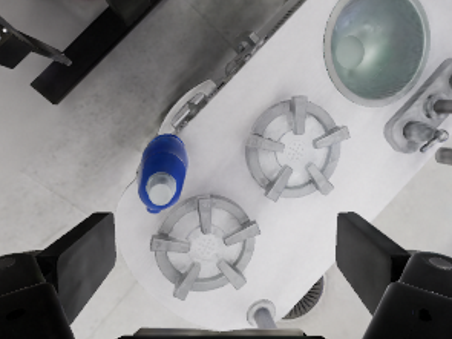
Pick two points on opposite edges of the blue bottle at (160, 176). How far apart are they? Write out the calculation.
Physical size ~ 8.5 cm
Opposite edges: (150, 213), (173, 135)
Apparent size = sqrt((173 - 150)**2 + (213 - 135)**2) = 81 px
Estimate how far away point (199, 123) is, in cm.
35.4
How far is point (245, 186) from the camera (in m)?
0.38
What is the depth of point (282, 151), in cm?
35.7
